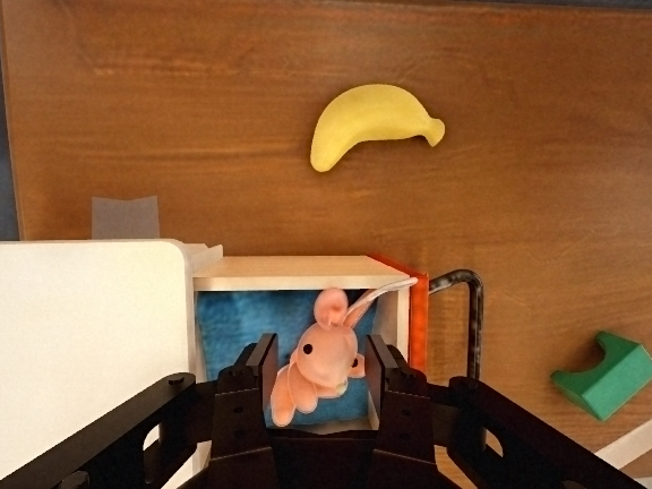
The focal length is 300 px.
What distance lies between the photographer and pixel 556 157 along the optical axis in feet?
0.804

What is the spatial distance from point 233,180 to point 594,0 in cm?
31.7

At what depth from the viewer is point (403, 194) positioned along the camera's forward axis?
232 mm

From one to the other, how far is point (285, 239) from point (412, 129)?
0.386 ft

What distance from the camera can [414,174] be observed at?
0.761ft

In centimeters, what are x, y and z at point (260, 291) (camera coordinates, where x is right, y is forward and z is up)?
(-3.6, 16.2, -2.6)

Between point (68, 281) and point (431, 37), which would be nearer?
point (68, 281)

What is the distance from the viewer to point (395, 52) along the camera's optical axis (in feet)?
0.733

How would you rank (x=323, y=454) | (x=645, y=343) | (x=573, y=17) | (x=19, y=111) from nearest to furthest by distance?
1. (x=323, y=454)
2. (x=19, y=111)
3. (x=573, y=17)
4. (x=645, y=343)

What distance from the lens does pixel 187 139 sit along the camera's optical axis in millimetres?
210

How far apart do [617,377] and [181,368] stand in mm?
301

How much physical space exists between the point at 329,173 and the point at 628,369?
0.874 feet

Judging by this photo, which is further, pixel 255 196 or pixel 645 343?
pixel 645 343

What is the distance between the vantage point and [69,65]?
197mm

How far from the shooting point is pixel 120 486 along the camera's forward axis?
72 millimetres

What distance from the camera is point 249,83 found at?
21.2cm

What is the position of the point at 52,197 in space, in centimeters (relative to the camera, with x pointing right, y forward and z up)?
(-19.0, 20.2, 3.2)
